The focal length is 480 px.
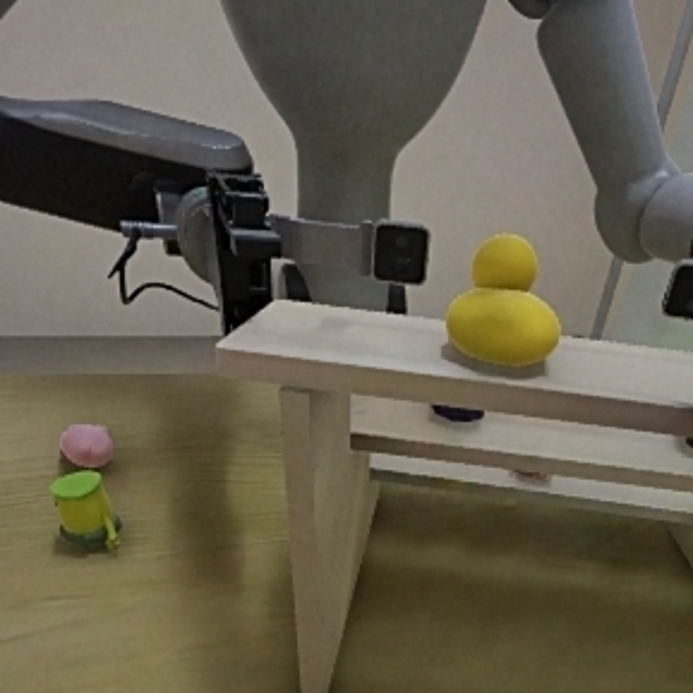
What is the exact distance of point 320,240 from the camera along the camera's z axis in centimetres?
39.5

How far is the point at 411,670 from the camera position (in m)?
0.214

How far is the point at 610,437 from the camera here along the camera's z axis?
23.0 centimetres

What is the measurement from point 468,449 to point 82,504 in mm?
230

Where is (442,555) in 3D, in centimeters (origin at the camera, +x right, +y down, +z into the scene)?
(6.5, 14.3, 29.7)

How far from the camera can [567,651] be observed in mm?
221

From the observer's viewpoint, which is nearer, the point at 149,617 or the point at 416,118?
the point at 149,617

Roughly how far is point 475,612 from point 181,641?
0.163 metres

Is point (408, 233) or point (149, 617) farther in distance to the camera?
point (408, 233)

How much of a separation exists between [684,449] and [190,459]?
35.8 centimetres

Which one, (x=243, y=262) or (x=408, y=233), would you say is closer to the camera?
(x=243, y=262)

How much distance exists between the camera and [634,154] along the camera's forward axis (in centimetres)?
60.2

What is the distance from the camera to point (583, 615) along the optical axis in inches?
9.64

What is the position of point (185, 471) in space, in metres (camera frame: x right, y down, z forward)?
(-0.124, 0.106, 0.393)

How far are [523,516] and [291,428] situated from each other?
26.4 centimetres

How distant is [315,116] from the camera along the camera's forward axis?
54.9 cm

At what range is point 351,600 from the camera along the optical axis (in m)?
0.260
